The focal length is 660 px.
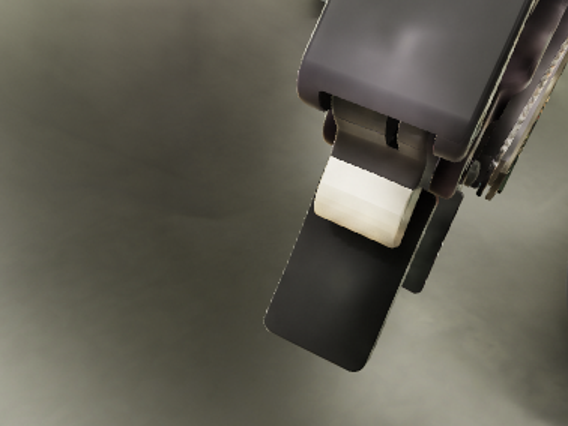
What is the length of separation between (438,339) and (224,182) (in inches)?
7.55

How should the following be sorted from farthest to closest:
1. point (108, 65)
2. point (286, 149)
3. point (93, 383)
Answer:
point (108, 65) > point (286, 149) > point (93, 383)

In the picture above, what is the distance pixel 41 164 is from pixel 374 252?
1.310ft

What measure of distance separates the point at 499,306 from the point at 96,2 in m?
0.54

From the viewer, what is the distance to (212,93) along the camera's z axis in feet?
1.89

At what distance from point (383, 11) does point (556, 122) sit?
560 mm

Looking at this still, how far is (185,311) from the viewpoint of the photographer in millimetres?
373

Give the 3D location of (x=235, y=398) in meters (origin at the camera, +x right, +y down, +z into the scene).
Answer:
(-0.023, 0.092, 0.330)

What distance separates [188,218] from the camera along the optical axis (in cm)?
43.9

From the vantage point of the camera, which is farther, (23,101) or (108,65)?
(108,65)

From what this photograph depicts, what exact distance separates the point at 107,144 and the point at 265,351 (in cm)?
22.6

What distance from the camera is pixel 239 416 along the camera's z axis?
32.2 cm

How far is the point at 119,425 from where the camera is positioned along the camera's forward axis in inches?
12.37

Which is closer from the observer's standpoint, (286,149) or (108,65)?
(286,149)

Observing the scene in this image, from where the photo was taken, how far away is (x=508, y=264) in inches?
16.80

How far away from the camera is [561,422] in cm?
33.0

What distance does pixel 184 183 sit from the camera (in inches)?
18.45

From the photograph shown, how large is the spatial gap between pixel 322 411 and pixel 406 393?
46 mm

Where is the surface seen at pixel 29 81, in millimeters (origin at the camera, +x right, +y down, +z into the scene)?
(-208, -109, 563)

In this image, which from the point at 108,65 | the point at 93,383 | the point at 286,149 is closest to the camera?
the point at 93,383

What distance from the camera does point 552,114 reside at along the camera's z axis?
60.6 centimetres

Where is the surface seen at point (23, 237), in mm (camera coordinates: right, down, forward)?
(-156, 15, 411)
